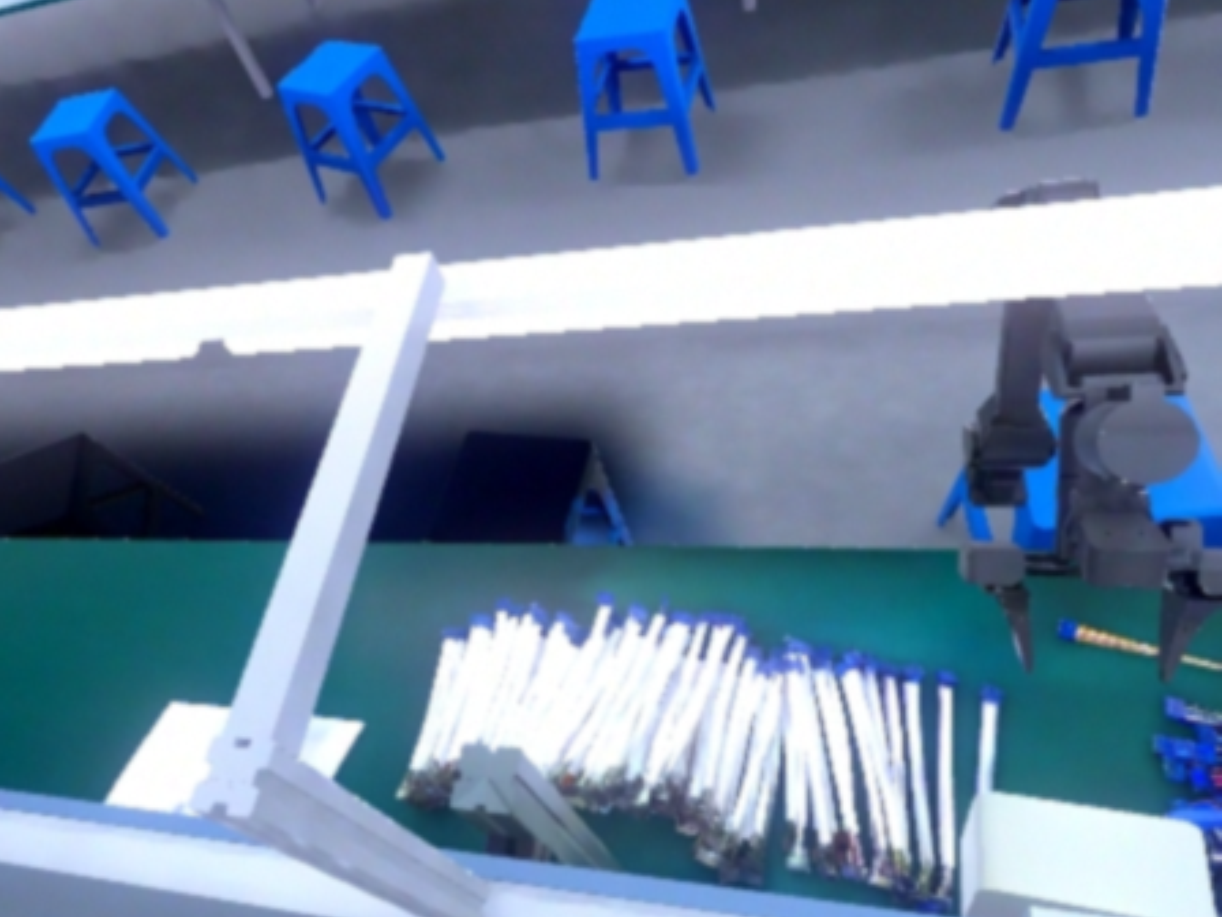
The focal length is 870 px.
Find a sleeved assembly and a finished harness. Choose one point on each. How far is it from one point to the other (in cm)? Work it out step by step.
Sleeved assembly: at (868, 768), depth: about 92.8 cm
Finished harness: at (912, 686), depth: about 97.1 cm
Difference in the image plane: about 10.1 cm
Depth difference = 97.1 - 92.8 = 4.3 cm
Distance = sqrt(difference in the image plane^2 + depth difference^2) = sqrt(10.1^2 + 4.3^2) = 11.0 cm
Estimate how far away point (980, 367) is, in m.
2.071
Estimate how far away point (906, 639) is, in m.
1.013
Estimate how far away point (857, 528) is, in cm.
192.3
